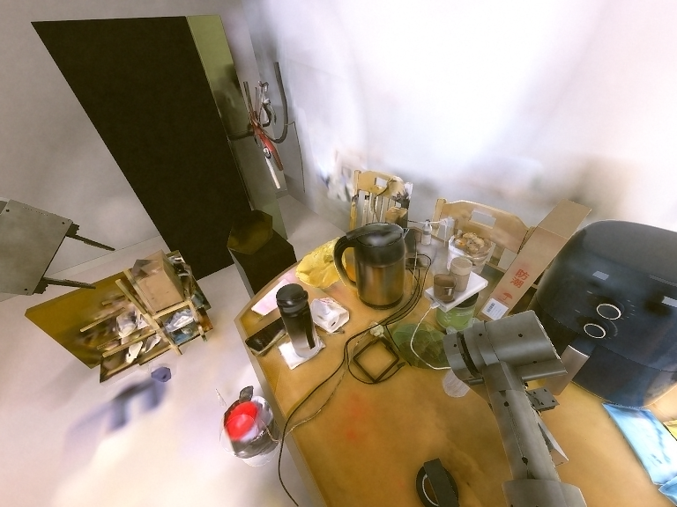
depth at the small brown container @ (x=444, y=293) (mm):
615
viewer distance to the electric kettle @ (x=371, y=258) (mm):
702
the white tissue pack @ (x=329, y=319) vs point (x=250, y=231) farther:
point (x=250, y=231)
closest to lens, the tall brown cardboard box @ (x=538, y=258) or point (x=464, y=330):
point (x=464, y=330)
the blue wipes pack @ (x=642, y=422) depth (from camera) (mm):
494
distance camera to point (x=251, y=308) (mm):
873
